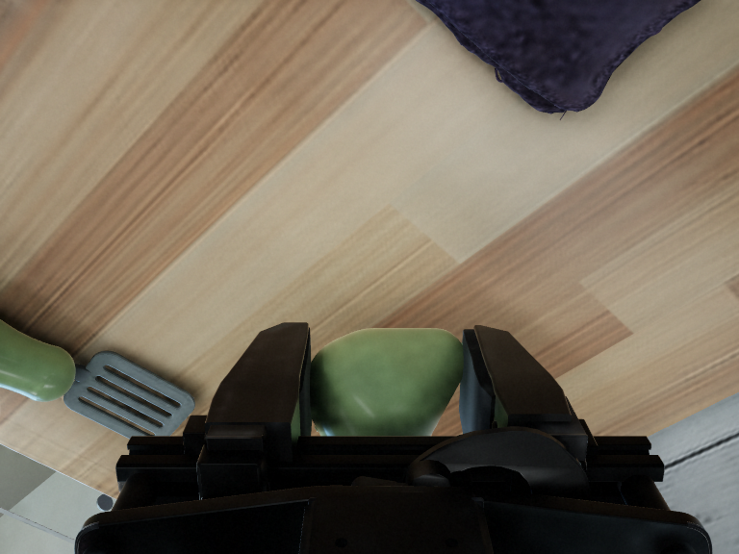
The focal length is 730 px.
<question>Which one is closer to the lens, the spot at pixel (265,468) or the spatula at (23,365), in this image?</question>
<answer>The spot at pixel (265,468)</answer>
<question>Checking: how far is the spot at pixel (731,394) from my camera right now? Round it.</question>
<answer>25cm</answer>
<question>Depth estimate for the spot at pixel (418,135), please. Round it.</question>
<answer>19cm</answer>
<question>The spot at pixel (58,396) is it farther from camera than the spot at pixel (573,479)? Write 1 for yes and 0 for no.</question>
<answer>1</answer>
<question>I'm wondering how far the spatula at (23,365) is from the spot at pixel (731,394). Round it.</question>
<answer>23cm</answer>
